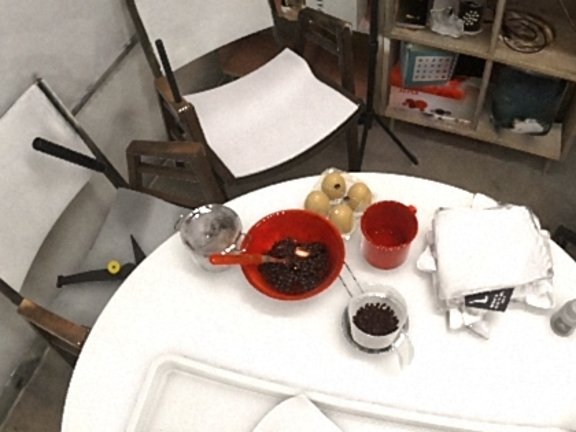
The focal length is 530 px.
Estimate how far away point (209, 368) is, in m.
0.724
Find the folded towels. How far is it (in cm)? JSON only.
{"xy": [473, 242], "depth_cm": 76.9}
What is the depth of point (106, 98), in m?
1.553
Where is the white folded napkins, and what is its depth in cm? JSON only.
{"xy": [471, 316], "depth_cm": 73.6}
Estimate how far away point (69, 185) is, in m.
1.309
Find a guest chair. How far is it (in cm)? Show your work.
Position in the image: (285, 100)
Edge pixels: (157, 100), (350, 38)
Span in the image = √((350 − 157)² + (100 − 38)²) = 203 px
True span ≈ 56.9 cm
Distance = focal length × true span ÷ span in the image = 530 × 56.9 ÷ 203 = 148.6 cm
